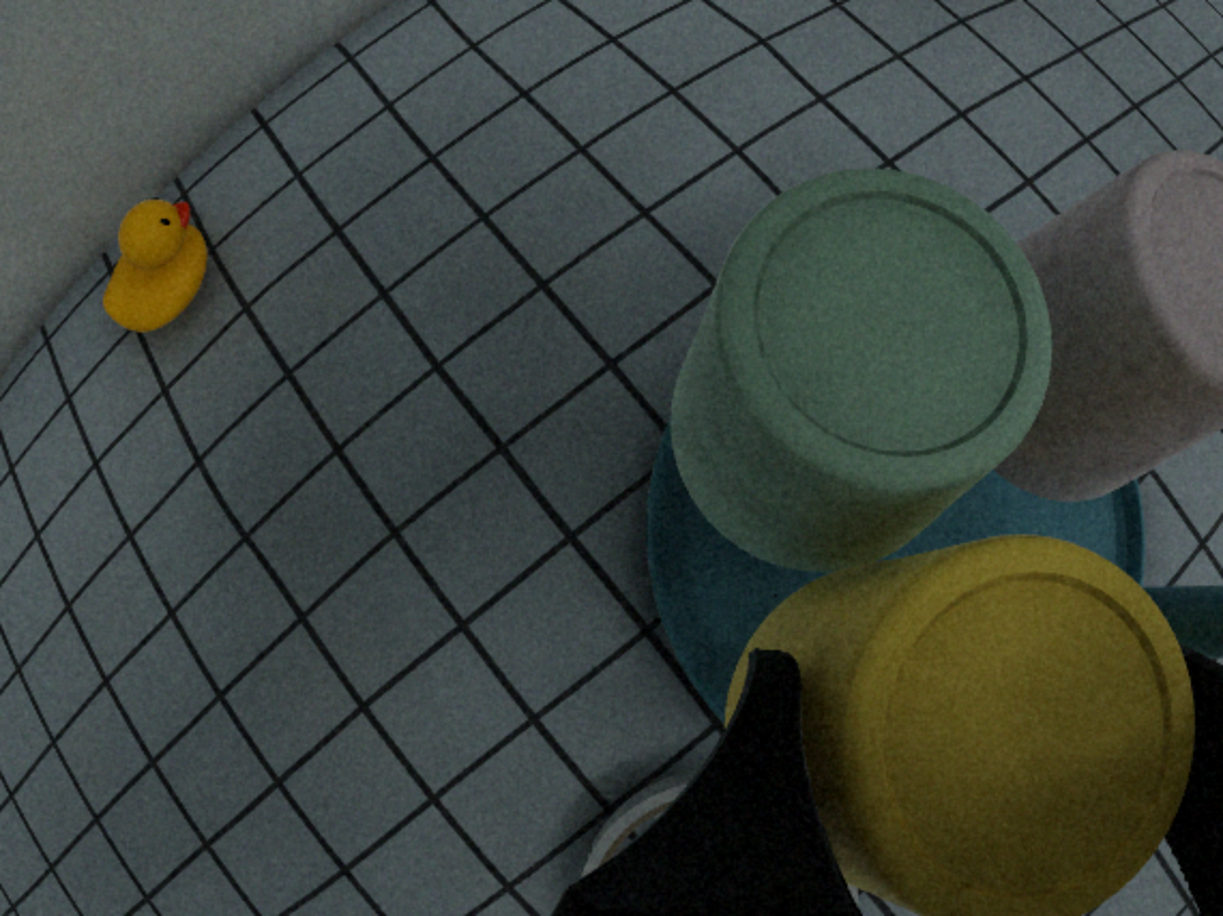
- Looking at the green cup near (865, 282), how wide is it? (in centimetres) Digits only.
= 5.2
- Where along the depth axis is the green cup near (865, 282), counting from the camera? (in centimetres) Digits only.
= 10.9
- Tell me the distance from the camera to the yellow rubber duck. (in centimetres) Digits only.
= 23.0
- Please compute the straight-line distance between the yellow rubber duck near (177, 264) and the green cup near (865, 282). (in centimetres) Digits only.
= 26.7
